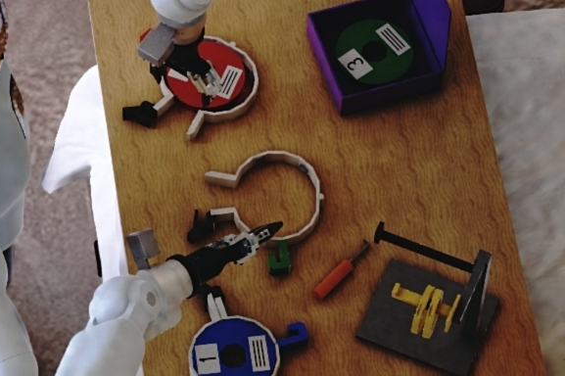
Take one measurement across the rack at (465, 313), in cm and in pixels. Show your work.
True size: about 18.1 cm
Edges: (378, 287), (491, 319)
Size in the image = sqrt((491 - 378)^2 + (319 - 287)^2) = 117 px
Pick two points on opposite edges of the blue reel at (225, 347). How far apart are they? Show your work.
True size: about 12.0 cm
Edges: (194, 347), (272, 347)
Size in the image = 272 - 194 = 78 px
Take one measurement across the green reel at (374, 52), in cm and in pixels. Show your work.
True size: about 12.8 cm
Edges: (335, 62), (412, 43)
Size in the image = sqrt((412 - 335)^2 + (62 - 43)^2) = 79 px
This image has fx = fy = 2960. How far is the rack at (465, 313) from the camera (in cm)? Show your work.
Depth = focal length * true size / size in the image = 2960 * 18.1 / 117 = 457.9 cm
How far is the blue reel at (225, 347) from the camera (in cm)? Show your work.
Depth = focal length * true size / size in the image = 2960 * 12.0 / 78 = 455.4 cm
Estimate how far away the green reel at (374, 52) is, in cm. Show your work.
Depth = focal length * true size / size in the image = 2960 * 12.8 / 79 = 479.6 cm
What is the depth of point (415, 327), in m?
4.295
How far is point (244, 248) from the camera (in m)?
4.420
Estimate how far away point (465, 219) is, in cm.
465.6
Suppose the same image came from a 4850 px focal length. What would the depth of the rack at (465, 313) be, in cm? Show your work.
Depth = focal length * true size / size in the image = 4850 * 18.1 / 117 = 750.3 cm
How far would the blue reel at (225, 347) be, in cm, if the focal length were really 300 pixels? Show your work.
Depth = focal length * true size / size in the image = 300 * 12.0 / 78 = 46.2 cm
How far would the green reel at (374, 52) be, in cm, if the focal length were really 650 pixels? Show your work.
Depth = focal length * true size / size in the image = 650 * 12.8 / 79 = 105.3 cm
